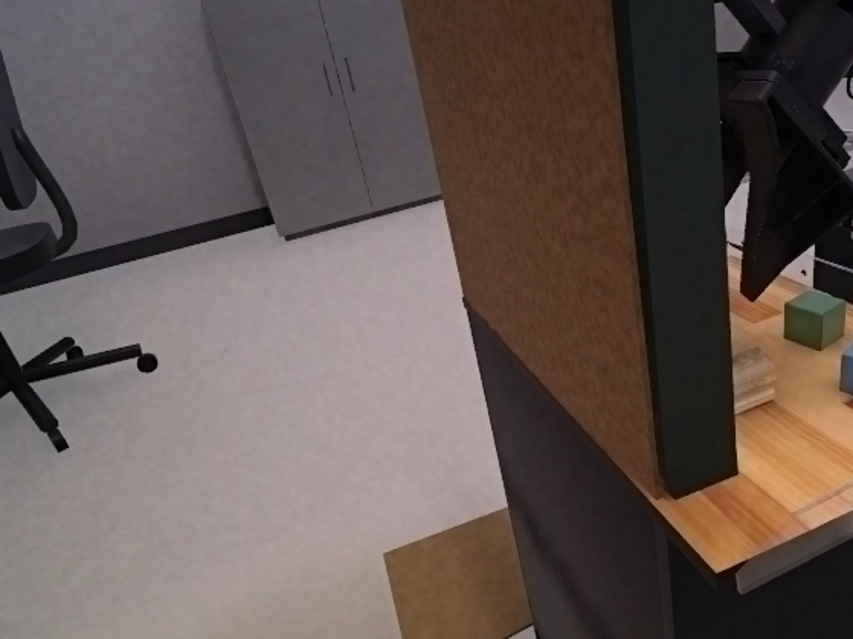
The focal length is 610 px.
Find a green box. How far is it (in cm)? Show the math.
Position in the image: (826, 314)
Endpoints: (784, 312), (844, 329)
Size in the image = sqrt((844 - 784)^2 + (329 - 312)^2) = 62 px
True size ≈ 4.2 cm
Depth = focal length * true size / size in the image = 610 * 4.2 / 62 = 41.3 cm
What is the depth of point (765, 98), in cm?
28.4
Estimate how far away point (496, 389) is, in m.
0.612
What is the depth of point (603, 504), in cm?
41.2
